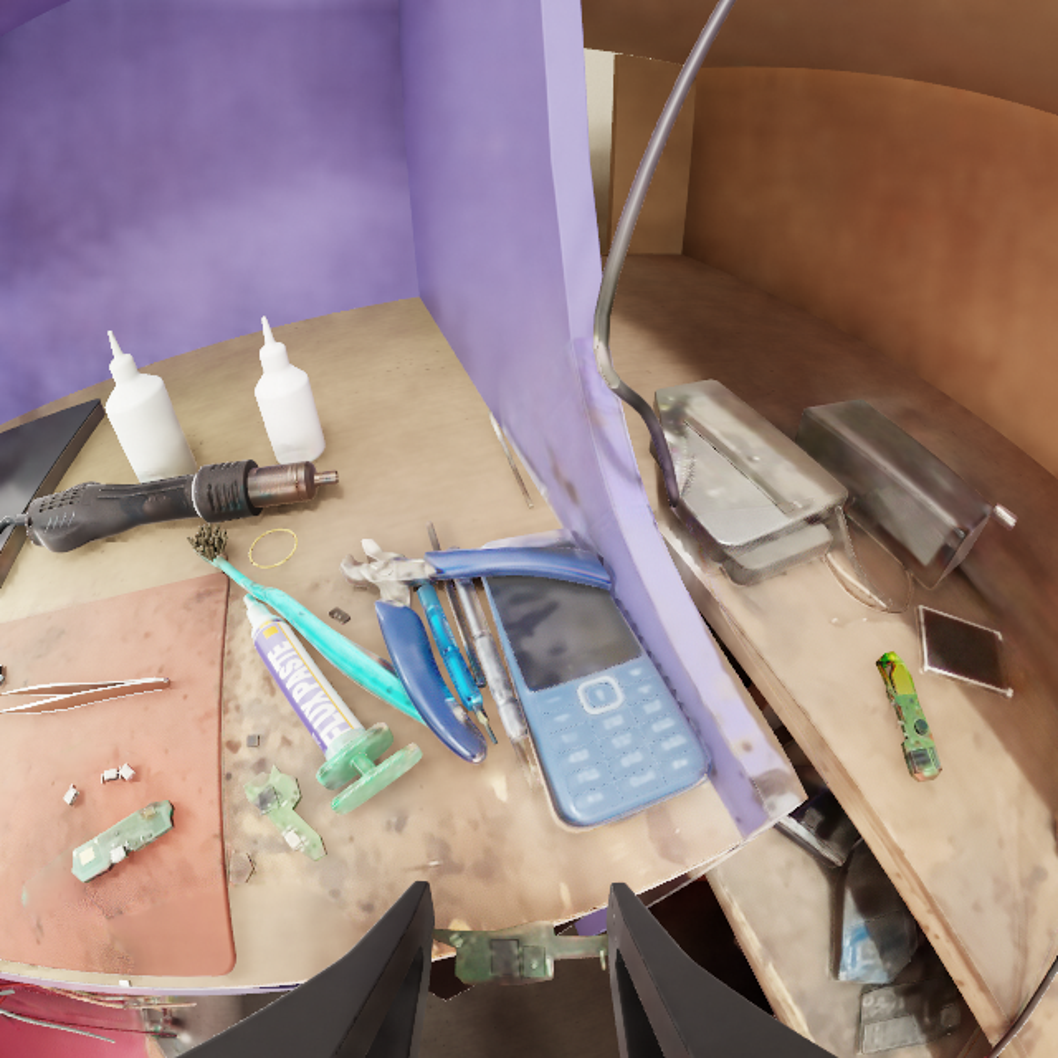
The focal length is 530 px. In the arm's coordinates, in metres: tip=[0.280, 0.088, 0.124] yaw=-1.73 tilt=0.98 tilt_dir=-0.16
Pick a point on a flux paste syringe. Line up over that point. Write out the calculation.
Flux paste syringe: pixel (280, 657)
Going straight down, the gripper lands at: (523, 920)
Gap right in the picture ≈ -0.096 m
Gap up in the picture ≈ 0.090 m
Picture right, in the arm's axes = (cos(yaw), sin(yaw)) = (cos(-1.73), sin(-1.73)) = (-0.159, -0.987)
Picture up, in the arm's axes = (-sin(yaw), cos(yaw)) = (0.987, -0.159)
Move = gap right · picture right + gap up · picture up = -0.096 · (-0.159, -0.987) + 0.090 · (0.987, -0.159) = (0.104, 0.080) m
Goal = tip + move = (0.280, 0.088) + (0.104, 0.080) = (0.384, 0.168) m
Distance to move = √(0.104² + 0.080²) = 0.131 m
Lined up already (within 0.02 m)? 0.131 ≥ 0.02, so no
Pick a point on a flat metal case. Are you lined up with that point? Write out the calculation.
Flat metal case: pixel (719, 433)
Going straight down, the gripper lands at: (523, 920)
Gap right in the picture ≈ 0.114 m
Gap up in the picture ≈ 0.238 m
Picture right, in the arm's axes = (cos(yaw), sin(yaw)) = (cos(-1.73), sin(-1.73)) = (-0.159, -0.987)
Picture up, in the arm's axes = (-sin(yaw), cos(yaw)) = (0.987, -0.159)
Move = gap right · picture right + gap up · picture up = 0.114 · (-0.159, -0.987) + 0.238 · (0.987, -0.159) = (0.217, -0.150) m
Goal = tip + move = (0.280, 0.088) + (0.217, -0.150) = (0.497, -0.062) m
Distance to move = √(0.217² + (-0.150)²) = 0.264 m
Lined up (within 0.02 m)? 0.264 ≥ 0.02, so no
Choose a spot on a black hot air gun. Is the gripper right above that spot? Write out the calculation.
Black hot air gun: pixel (88, 501)
Going straight down, the gripper lands at: (523, 920)
Gap right in the picture ≈ -0.262 m
Gap up in the picture ≈ 0.174 m
Picture right, in the arm's axes = (cos(yaw), sin(yaw)) = (cos(-1.73), sin(-1.73)) = (-0.159, -0.987)
Picture up, in the arm's axes = (-sin(yaw), cos(yaw)) = (0.987, -0.159)
Move = gap right · picture right + gap up · picture up = -0.262 · (-0.159, -0.987) + 0.174 · (0.987, -0.159) = (0.213, 0.231) m
Goal = tip + move = (0.280, 0.088) + (0.213, 0.231) = (0.493, 0.319) m
Distance to move = √(0.213² + 0.231²) = 0.314 m
Lined up (within 0.02 m)? 0.314 ≥ 0.02, so no
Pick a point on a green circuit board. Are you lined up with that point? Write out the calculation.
Green circuit board: pixel (96, 850)
Going straight down, the gripper lands at: (523, 920)
Gap right in the picture ≈ -0.167 m
Gap up in the picture ≈ -0.006 m (as if seen from straight overhead; perspective puts the point's pixel above the landing spot)
Picture right, in the arm's axes = (cos(yaw), sin(yaw)) = (cos(-1.73), sin(-1.73)) = (-0.159, -0.987)
Picture up, in the arm's axes = (-sin(yaw), cos(yaw)) = (0.987, -0.159)
Move = gap right · picture right + gap up · picture up = -0.167 · (-0.159, -0.987) + (-0.006) · (0.987, -0.159) = (0.021, 0.166) m
Goal = tip + move = (0.280, 0.088) + (0.021, 0.166) = (0.301, 0.254) m
Distance to move = √(0.021² + 0.166²) = 0.167 m
Lined up (within 0.02 m)? 0.167 ≥ 0.02, so no
